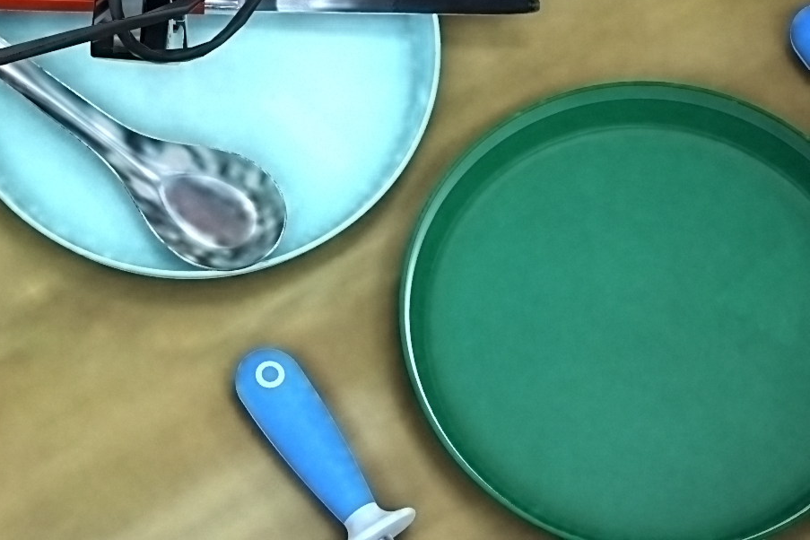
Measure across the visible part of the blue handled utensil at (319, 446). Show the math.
Physical size ≈ 2.1 cm
Edge pixels: (293, 469), (339, 431)
Apparent size = √((339 − 293)² + (469 − 431)²) = 60 px
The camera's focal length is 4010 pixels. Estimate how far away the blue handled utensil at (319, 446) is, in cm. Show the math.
Distance = focal length × physical size ÷ apparent size = 4010 × 2.1 ÷ 60 = 140.3 cm
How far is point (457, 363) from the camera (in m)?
1.457
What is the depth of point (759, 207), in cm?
148.5
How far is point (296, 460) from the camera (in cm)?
142.8
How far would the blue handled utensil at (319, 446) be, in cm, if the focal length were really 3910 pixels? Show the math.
Distance = focal length × physical size ÷ apparent size = 3910 × 2.1 ÷ 60 = 136.8 cm
